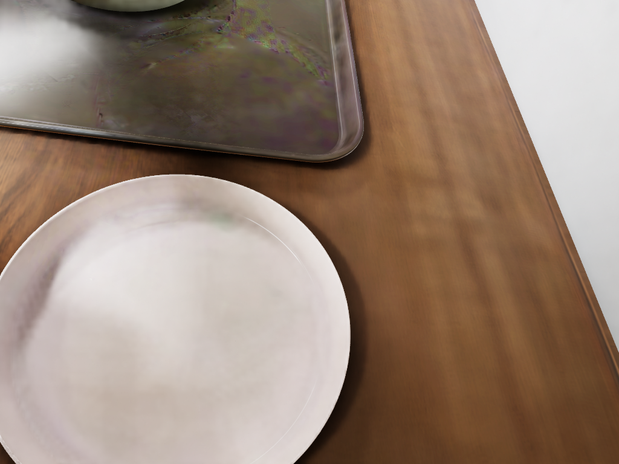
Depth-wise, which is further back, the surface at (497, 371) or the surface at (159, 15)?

surface at (159, 15)

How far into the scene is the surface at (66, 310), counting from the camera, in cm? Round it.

24

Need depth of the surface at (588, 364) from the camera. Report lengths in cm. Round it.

31

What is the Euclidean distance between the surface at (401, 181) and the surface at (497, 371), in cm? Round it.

16

